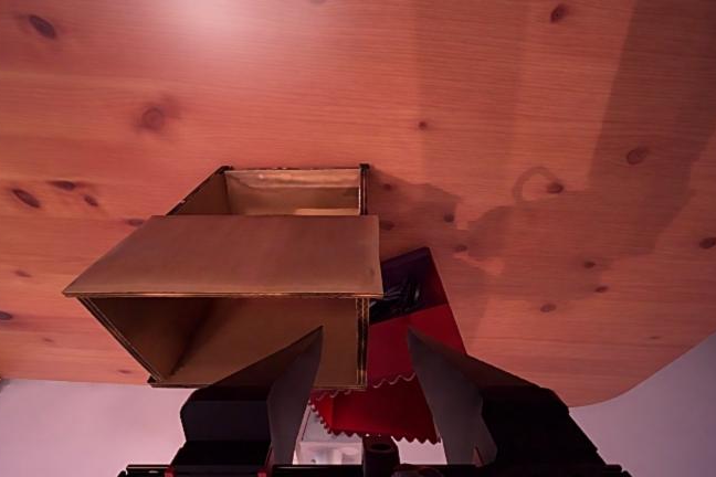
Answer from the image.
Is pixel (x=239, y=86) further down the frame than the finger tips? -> no
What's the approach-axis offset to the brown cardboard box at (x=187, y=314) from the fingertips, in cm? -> 4.4 cm
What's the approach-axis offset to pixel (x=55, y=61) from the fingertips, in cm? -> 11.6 cm
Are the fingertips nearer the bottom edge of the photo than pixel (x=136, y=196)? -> yes
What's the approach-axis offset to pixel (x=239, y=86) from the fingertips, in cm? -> 12.1 cm
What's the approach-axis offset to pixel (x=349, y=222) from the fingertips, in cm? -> 3.1 cm
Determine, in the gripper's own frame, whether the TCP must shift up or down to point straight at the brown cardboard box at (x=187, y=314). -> down
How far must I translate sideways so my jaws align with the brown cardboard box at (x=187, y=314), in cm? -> left 14.0 cm
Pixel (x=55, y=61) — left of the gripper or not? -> yes
